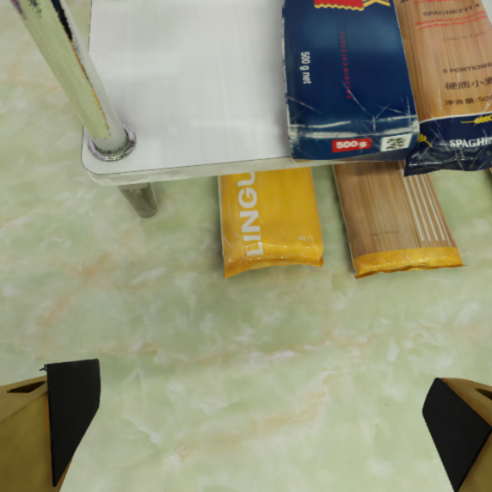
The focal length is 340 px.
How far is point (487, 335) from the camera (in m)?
0.263
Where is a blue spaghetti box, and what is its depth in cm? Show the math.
Location: (341, 122)
Opposite edges: (283, 80), (409, 74)
Span in pixels = √((409 - 283)² + (80 - 74)²) = 126 px
True span ≈ 7.4 cm
Depth = focal length · true span / span in pixels = 340 · 7.4 / 126 = 20.0 cm
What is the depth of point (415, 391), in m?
0.247
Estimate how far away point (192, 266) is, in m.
0.276
